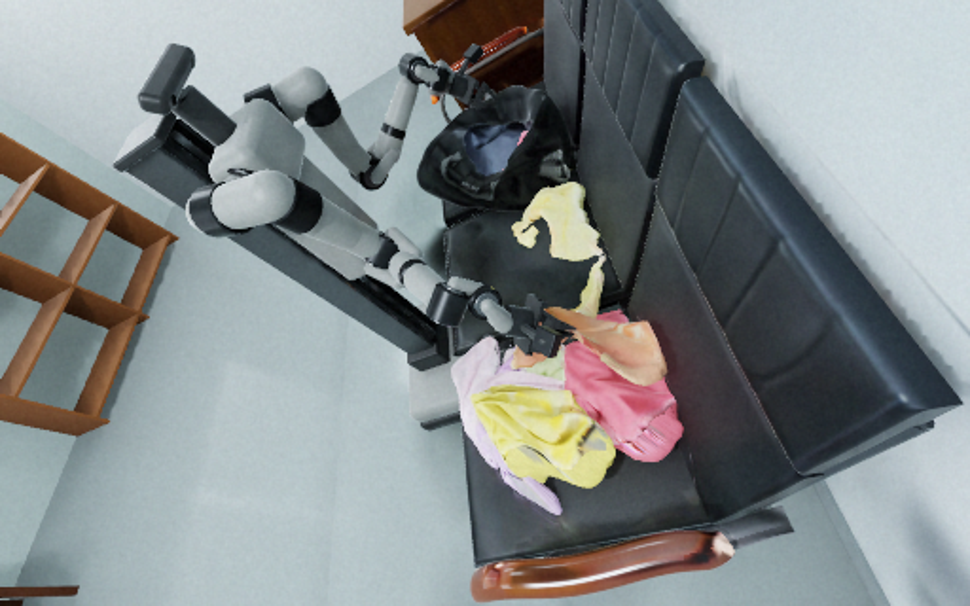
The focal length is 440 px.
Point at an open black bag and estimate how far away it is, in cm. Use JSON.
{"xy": [472, 144], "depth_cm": 165.7}
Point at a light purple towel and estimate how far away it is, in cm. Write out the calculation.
Pixel: (521, 483)
Endpoints: (496, 461), (560, 511)
Size in the image = sqrt((560 - 496)^2 + (511 - 461)^2) = 81 px
Physical size: about 16.6 cm
Distance = focal length * physical size / size in the image = 440 * 16.6 / 81 = 90.2 cm
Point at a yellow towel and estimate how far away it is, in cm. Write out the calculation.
Pixel: (533, 430)
Endpoints: (485, 428), (613, 443)
Size in the image = sqrt((613 - 485)^2 + (443 - 428)^2) = 129 px
Physical size: about 26.6 cm
Distance = focal length * physical size / size in the image = 440 * 26.6 / 129 = 90.7 cm
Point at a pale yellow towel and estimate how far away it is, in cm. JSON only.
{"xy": [561, 209], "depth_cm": 123.4}
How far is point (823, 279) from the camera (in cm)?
41.6
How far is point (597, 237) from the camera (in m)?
1.202
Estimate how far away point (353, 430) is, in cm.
186.6
